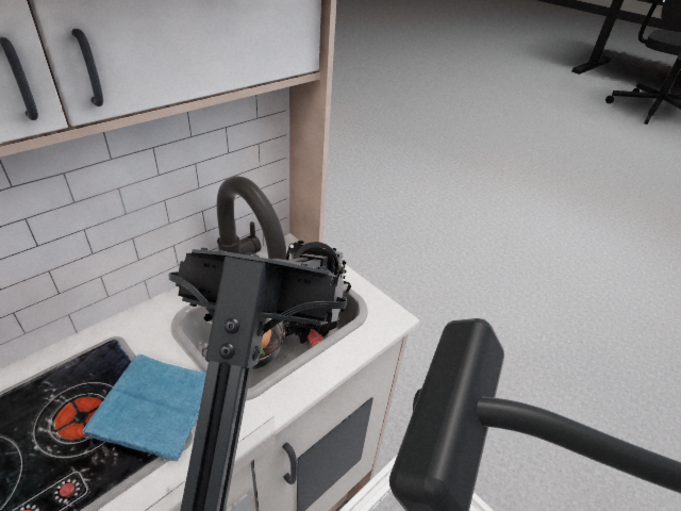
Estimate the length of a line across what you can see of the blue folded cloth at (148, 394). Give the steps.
Physical size ≈ 10.9 cm
Edges: (133, 449), (158, 361)
Apparent size = sqrt((158 - 133)^2 + (449 - 361)^2) = 91 px
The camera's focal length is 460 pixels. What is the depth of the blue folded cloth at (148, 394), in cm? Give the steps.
Distance from the camera = focal length * physical size / apparent size = 460 * 10.9 / 91 = 55.1 cm
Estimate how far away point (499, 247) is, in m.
1.941
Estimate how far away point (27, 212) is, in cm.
48.3
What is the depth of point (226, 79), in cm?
49.4
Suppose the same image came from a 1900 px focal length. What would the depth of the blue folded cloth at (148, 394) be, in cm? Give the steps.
Distance from the camera = focal length * physical size / apparent size = 1900 * 10.9 / 91 = 227.6 cm
